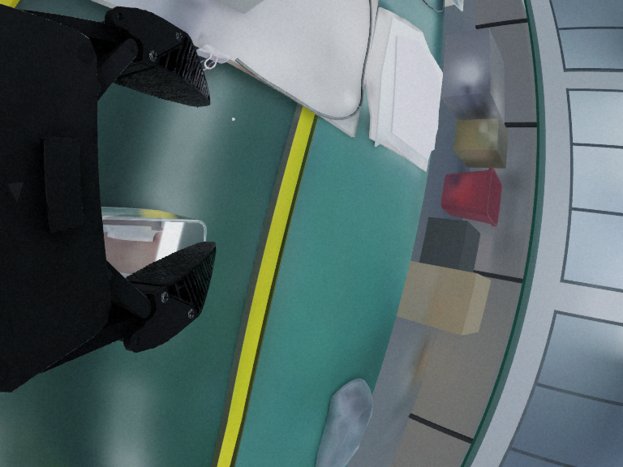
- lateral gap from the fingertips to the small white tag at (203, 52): 85 mm to the left
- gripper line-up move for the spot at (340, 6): 61 mm to the right; 296 mm up
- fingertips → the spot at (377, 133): 418 mm
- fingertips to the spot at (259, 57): 250 mm
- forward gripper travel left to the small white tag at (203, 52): 136 mm
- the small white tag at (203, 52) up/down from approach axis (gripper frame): 145 mm up
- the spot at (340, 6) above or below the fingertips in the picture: above
